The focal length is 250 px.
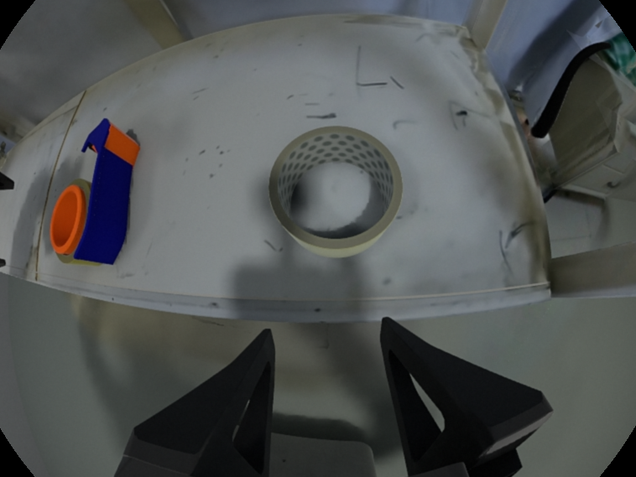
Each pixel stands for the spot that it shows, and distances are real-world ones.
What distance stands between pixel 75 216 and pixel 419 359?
14.02 inches

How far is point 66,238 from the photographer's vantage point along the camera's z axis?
19.1 cm

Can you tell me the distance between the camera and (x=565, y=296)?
0.496 ft

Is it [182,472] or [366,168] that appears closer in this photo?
[182,472]

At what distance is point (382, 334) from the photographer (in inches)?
4.13

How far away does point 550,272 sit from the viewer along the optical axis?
0.175 metres

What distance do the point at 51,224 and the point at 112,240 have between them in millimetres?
97

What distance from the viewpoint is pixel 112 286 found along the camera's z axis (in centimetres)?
21.2

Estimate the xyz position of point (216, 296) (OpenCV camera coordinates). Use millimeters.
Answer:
(-87, 49, 201)

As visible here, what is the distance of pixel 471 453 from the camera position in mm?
33

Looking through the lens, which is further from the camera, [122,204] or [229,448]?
[122,204]

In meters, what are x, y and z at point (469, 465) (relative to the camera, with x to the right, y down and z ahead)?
(0.034, 0.050, 0.033)

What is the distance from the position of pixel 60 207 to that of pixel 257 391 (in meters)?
0.299

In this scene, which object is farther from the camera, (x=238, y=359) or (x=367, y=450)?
(x=367, y=450)

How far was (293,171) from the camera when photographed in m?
0.191

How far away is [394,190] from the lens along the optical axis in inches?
6.18
